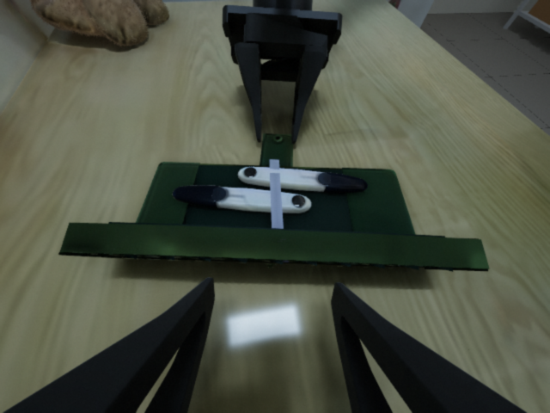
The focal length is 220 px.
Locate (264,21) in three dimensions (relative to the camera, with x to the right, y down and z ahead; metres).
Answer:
(-0.009, -0.152, 0.180)

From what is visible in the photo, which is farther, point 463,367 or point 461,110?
point 461,110

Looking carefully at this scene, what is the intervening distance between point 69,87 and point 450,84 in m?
0.493

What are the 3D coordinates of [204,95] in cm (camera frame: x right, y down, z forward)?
(-8.6, -13.4, 26.6)

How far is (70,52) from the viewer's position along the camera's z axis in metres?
0.303

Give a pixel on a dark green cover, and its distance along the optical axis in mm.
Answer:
[365,218], 183 mm

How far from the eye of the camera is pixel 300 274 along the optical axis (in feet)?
0.531

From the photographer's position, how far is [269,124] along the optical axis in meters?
0.244

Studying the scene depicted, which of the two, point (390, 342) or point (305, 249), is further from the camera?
point (305, 249)

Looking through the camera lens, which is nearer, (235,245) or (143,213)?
(235,245)

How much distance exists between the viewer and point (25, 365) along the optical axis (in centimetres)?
12.8

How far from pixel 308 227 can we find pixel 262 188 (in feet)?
0.179

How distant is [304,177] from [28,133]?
282 mm

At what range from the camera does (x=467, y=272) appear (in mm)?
168

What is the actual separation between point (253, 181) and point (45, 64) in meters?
0.338

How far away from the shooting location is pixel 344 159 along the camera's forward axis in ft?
0.728

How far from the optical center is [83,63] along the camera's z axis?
0.953ft

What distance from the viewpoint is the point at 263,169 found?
19.4cm
